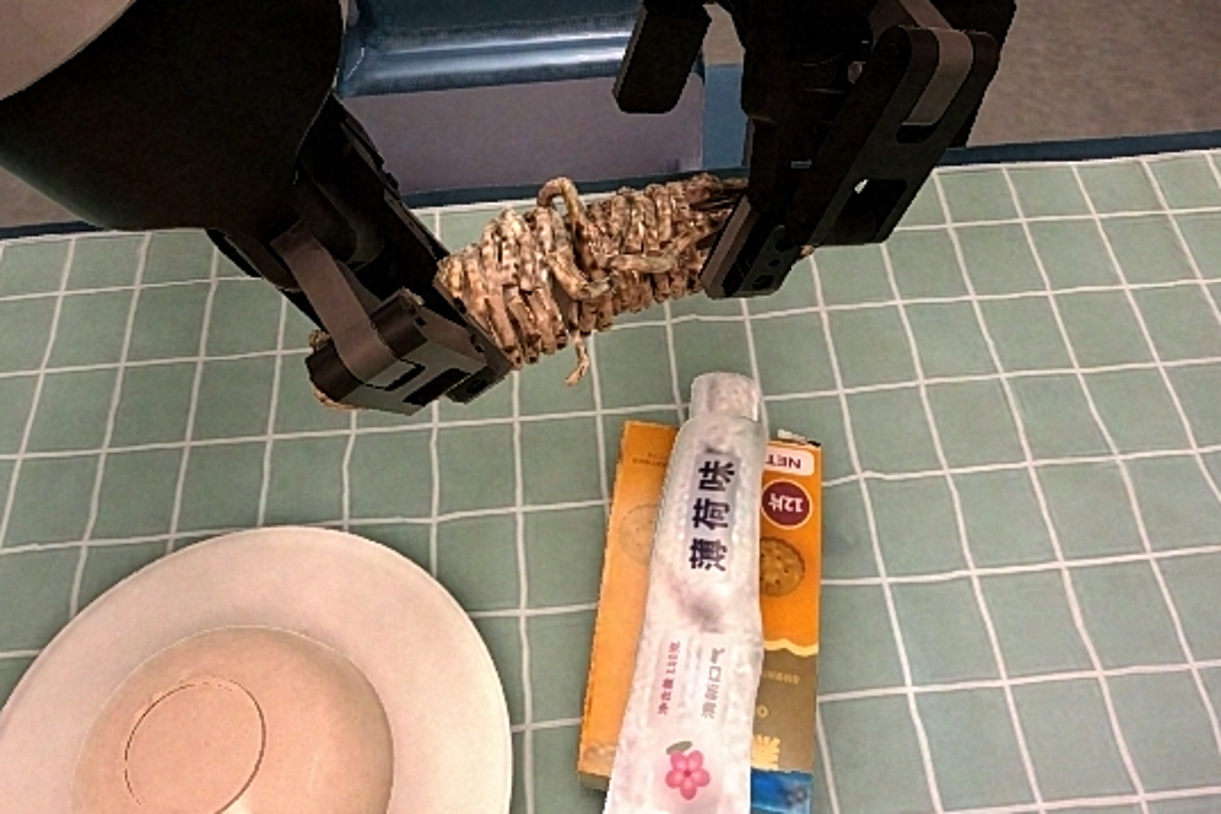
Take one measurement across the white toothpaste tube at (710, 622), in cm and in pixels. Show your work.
True size ~ 4.5 cm
Edges: (643, 617), (761, 627)
Size in pixels = sqrt((761 - 643)**2 + (627 - 617)**2) = 118 px
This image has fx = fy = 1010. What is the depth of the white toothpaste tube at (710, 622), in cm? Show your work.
Depth = focal length * true size / size in pixels = 1010 * 4.5 / 118 = 38.5 cm
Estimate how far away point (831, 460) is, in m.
0.470
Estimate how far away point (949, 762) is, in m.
0.398
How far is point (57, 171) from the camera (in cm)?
18.4
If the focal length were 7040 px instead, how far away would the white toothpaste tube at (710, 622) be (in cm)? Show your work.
Depth = focal length * true size / size in pixels = 7040 * 4.5 / 118 = 268.5 cm
